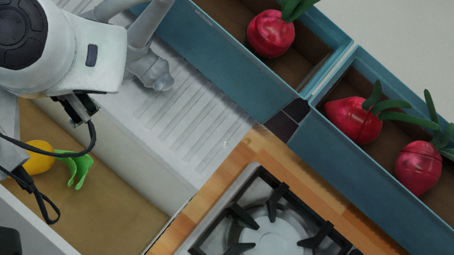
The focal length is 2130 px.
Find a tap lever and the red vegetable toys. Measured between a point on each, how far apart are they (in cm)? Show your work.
Tap lever: pixel (161, 81), depth ≈ 227.5 cm
Red vegetable toys: pixel (358, 122), depth ≈ 225.3 cm
Difference in the image plane ≈ 21.4 cm
Depth difference = 227.5 - 225.3 = 2.2 cm
Total distance = √(difference in the image plane² + depth difference²) = √(21.4² + 2.2²) = 21.5 cm
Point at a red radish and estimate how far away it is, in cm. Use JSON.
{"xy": [420, 165], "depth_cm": 225.5}
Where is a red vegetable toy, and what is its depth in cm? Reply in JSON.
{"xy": [277, 33], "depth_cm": 226.0}
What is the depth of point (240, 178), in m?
2.35
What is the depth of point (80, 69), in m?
1.96
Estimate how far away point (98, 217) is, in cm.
238.1
